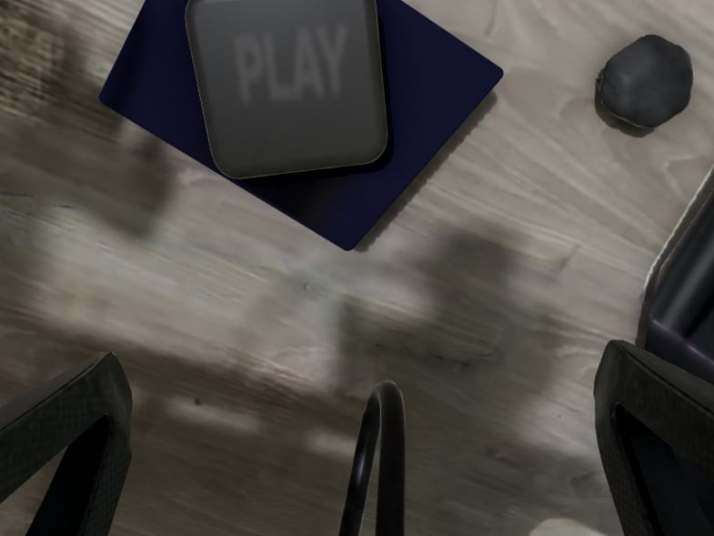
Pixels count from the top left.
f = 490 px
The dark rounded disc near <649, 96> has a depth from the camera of 27.8 centimeters.
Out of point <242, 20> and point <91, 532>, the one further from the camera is point <242, 20>.
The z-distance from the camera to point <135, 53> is 25.5 centimeters.
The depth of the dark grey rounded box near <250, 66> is 23.0 centimeters.
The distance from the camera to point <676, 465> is 8.6 centimeters.
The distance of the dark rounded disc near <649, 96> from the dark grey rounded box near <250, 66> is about 21.8 centimeters.
